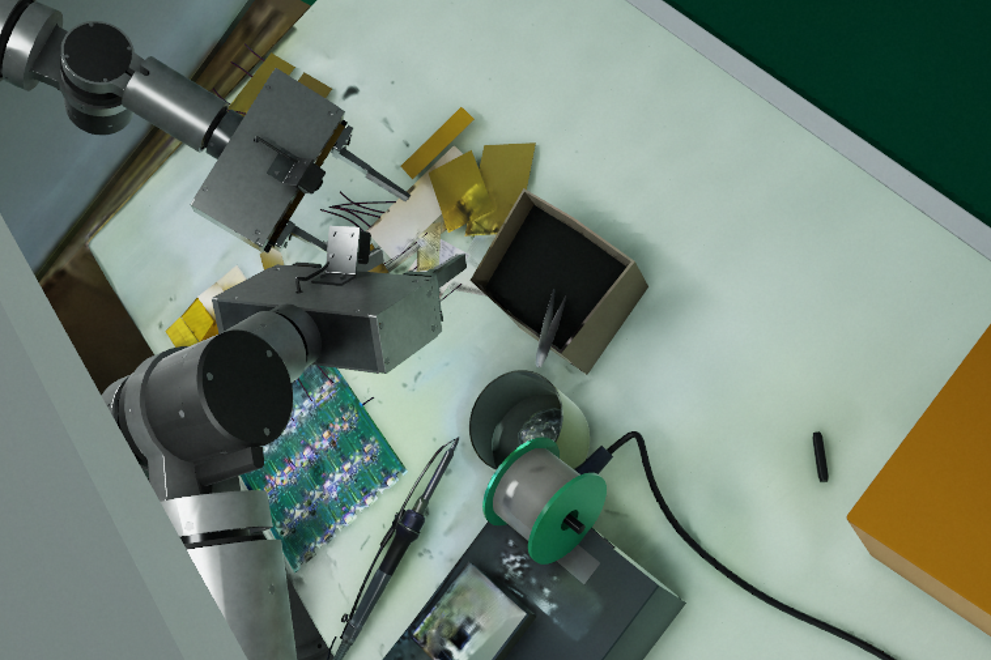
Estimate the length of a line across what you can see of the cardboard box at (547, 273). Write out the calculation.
Physical size: about 14.0 cm
Edge pixels: (495, 237), (621, 325)
Size in the image = sqrt((621 - 495)^2 + (325 - 237)^2) = 154 px
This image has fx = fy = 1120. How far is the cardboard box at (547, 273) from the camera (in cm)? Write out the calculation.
Depth = focal length * physical size / size in the image = 1120 * 14.0 / 154 = 101.8 cm
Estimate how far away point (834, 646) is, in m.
0.801
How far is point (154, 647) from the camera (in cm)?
35.8
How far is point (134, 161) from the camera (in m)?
1.361
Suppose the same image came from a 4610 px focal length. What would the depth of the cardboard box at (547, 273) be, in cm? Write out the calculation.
Depth = focal length * physical size / size in the image = 4610 * 14.0 / 154 = 419.1 cm
